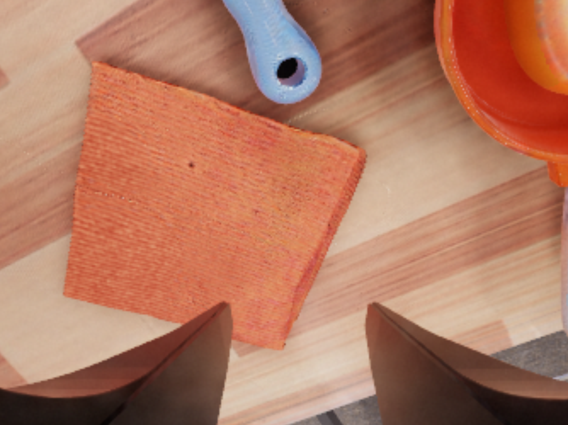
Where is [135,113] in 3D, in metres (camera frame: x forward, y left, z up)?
(0.164, 0.055, 0.037)

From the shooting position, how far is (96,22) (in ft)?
0.516

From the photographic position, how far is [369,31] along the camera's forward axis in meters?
0.150

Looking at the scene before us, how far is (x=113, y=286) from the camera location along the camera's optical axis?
0.645 ft

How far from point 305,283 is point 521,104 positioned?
0.352 feet

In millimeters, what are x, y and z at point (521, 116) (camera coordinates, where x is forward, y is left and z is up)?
(154, -84, 34)

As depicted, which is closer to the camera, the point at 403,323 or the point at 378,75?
the point at 403,323

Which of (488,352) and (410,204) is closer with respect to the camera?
(410,204)

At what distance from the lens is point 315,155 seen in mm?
163

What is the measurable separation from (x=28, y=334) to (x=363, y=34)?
205mm

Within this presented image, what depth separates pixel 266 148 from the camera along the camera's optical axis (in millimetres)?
165

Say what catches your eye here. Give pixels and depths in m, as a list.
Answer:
- orange napkin [176, 169]: 0.172 m

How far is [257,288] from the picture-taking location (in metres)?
0.189

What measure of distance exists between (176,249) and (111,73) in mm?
73

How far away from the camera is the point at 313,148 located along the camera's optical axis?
6.40 inches

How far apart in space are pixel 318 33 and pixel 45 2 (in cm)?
9.7

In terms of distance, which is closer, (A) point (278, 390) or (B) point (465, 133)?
(B) point (465, 133)

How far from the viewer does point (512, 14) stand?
131 mm
